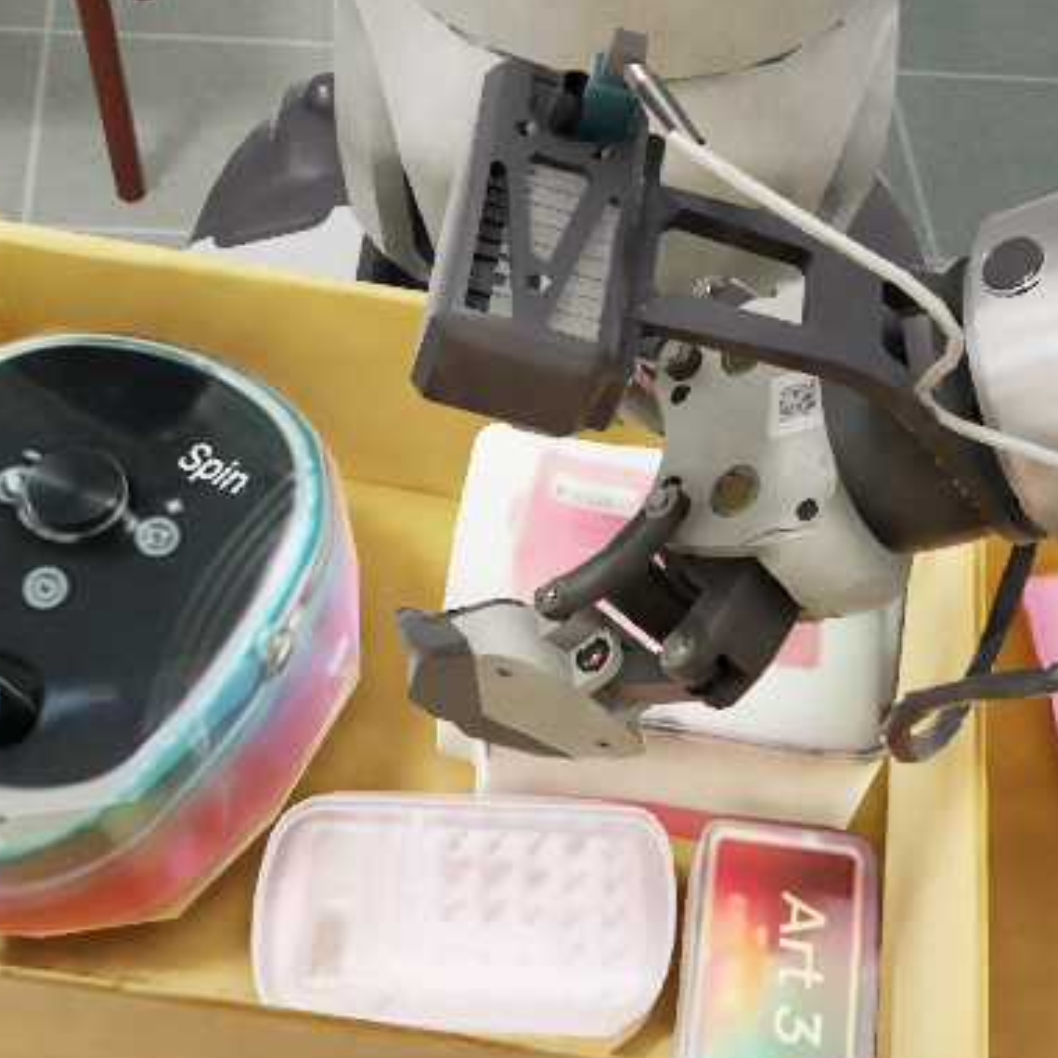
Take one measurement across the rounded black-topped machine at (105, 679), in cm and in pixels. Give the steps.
Physical size ≈ 17.9 cm
Endpoints: (46, 329), (147, 921)
Apparent size = √((147 - 46)² + (921 - 329)²) = 601 px
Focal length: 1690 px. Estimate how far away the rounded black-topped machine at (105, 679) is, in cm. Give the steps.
Distance = focal length × physical size / apparent size = 1690 × 17.9 / 601 = 50.3 cm
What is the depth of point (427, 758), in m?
0.55
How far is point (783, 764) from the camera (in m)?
0.49
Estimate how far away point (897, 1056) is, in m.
0.48
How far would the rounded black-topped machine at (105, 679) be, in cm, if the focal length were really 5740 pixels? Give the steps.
Distance = focal length × physical size / apparent size = 5740 × 17.9 / 601 = 171.0 cm
